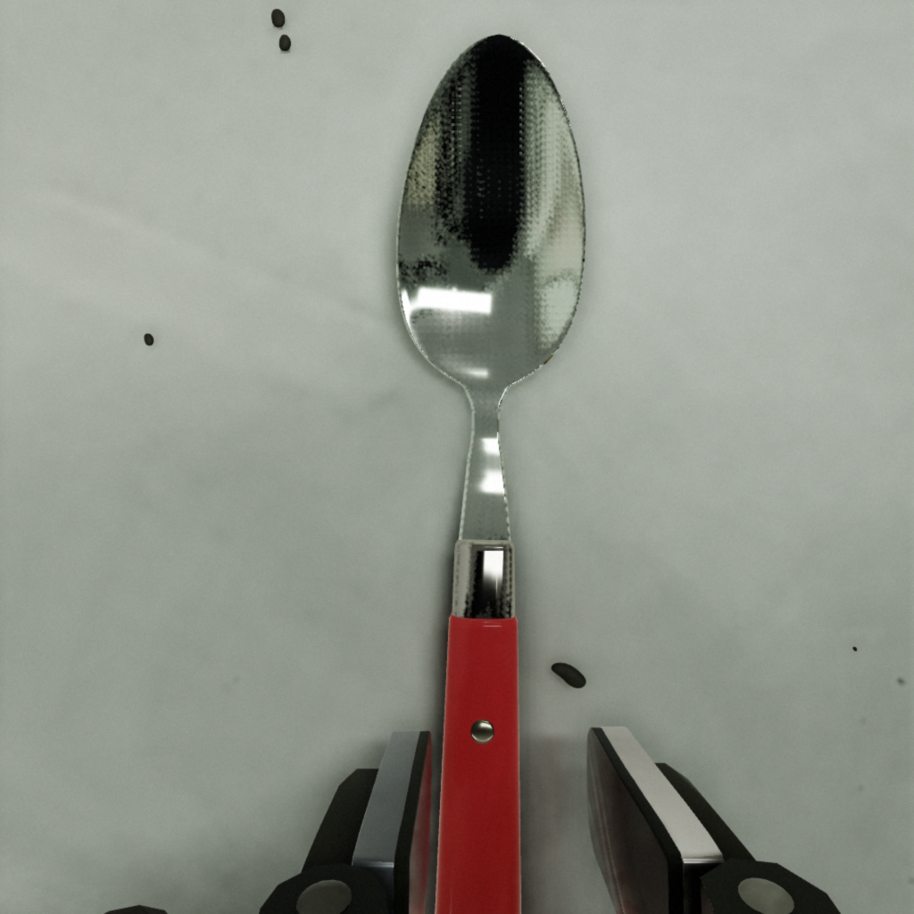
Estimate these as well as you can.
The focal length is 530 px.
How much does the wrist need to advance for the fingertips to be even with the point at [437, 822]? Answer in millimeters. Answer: 16 mm
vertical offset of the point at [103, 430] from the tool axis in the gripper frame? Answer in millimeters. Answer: 65 mm up
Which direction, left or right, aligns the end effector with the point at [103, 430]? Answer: Left
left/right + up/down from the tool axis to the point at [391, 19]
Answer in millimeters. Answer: 24 mm to the left, 158 mm up
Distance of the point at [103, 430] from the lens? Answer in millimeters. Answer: 115 mm
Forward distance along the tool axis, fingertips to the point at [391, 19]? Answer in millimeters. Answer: 15 mm
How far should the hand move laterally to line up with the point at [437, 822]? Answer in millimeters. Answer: 13 mm to the left
